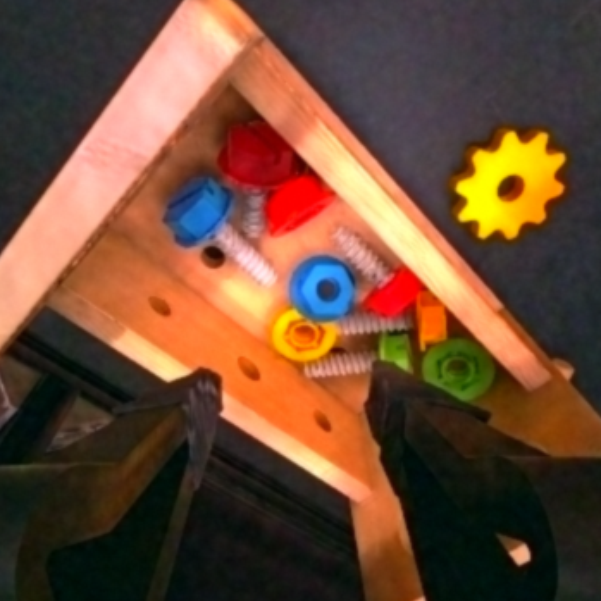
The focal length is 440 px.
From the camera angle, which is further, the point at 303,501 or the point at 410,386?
the point at 303,501

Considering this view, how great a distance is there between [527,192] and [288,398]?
0.521 feet

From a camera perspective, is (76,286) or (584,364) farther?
(584,364)

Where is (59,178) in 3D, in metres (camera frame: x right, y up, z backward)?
(-0.048, 0.024, -0.089)

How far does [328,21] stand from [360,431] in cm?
21.5

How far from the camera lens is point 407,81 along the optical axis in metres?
0.20

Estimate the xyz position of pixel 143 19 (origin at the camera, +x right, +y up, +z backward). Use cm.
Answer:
(-6.4, 11.5, -18.5)

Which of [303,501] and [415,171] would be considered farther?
[303,501]

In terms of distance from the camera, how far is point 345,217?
0.22 meters

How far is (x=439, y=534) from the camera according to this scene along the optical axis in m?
0.09

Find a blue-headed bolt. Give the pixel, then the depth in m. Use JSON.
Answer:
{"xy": [202, 209], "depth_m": 0.181}

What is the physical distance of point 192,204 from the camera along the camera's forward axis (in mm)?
180

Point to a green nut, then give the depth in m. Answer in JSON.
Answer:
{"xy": [460, 384], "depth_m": 0.222}

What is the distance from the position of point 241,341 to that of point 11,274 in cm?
14.2

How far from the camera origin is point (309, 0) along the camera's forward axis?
18.4 cm

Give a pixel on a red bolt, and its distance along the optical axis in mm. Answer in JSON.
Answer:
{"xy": [254, 147], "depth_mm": 172}

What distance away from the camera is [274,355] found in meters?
0.25

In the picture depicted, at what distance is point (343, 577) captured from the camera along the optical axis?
0.35m

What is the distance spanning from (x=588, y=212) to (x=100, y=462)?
0.26m

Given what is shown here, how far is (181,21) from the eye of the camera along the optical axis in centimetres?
7.7
